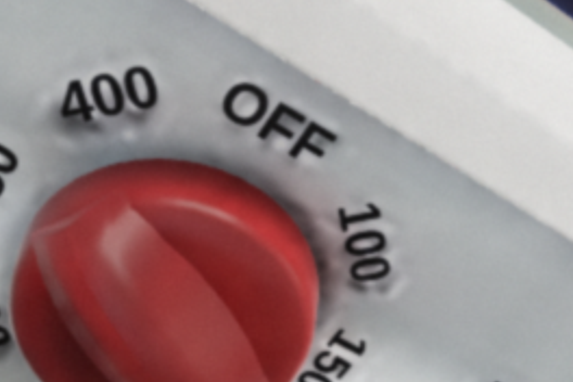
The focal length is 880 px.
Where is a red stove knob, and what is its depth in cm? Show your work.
Location: (172, 350)
Opposite edges: (15, 260), (314, 334)
Span in pixels = sqrt((314 - 15)**2 + (334 - 260)**2) = 308 px
Physical span ~ 3.7 cm
Depth = focal length * physical span / span in pixels = 880 * 3.7 / 308 = 10.6 cm
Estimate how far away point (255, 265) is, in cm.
10.4
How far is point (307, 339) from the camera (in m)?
0.111
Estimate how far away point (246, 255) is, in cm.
10.3
